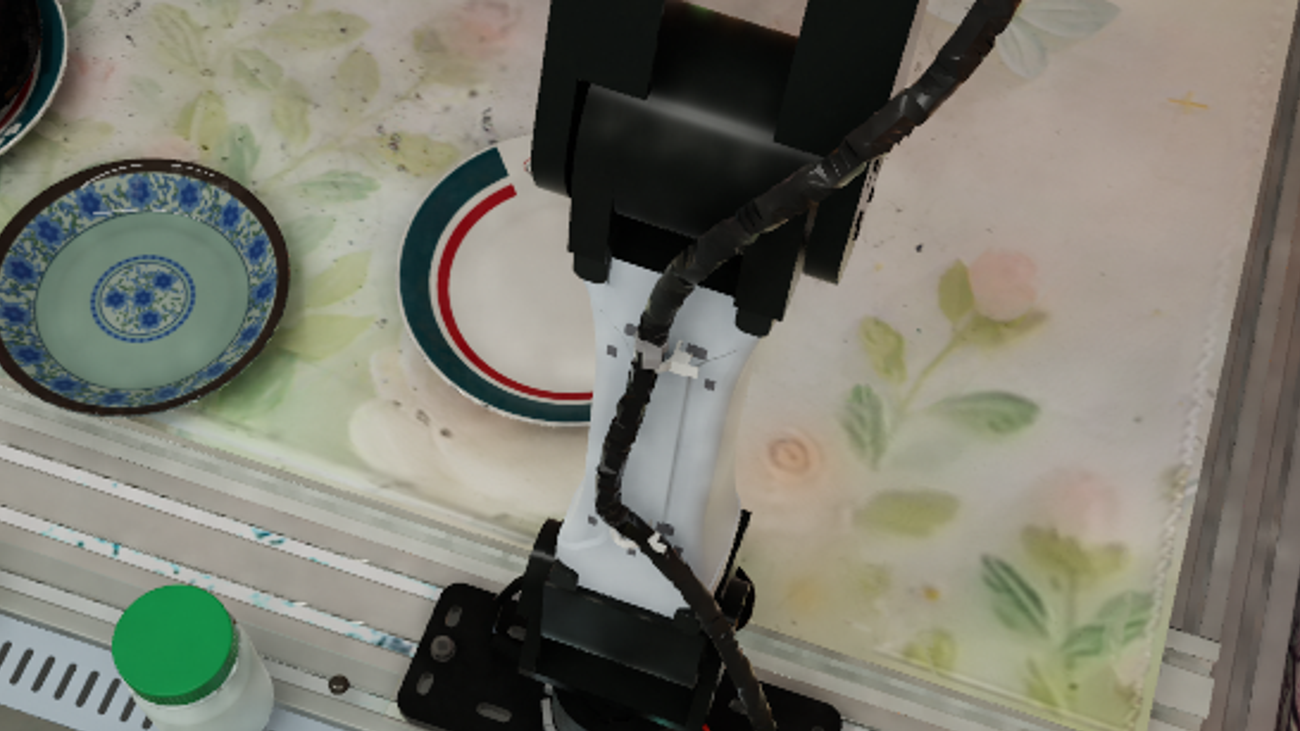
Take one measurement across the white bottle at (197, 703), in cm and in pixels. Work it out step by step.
True span ≈ 5.0 cm
Opposite edges: (160, 728), (261, 661)
Span in the image = √((261 − 160)² + (728 − 661)²) = 121 px
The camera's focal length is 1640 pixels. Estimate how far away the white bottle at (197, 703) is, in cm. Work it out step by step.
Distance from the camera = focal length × true span / span in the image = 1640 × 5.0 / 121 = 67.8 cm
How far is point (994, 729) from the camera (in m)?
0.789
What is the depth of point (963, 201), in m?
0.912
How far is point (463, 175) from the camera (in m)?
0.874
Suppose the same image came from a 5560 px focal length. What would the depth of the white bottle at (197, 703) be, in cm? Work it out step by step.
Distance from the camera = focal length × true span / span in the image = 5560 × 5.0 / 121 = 229.8 cm
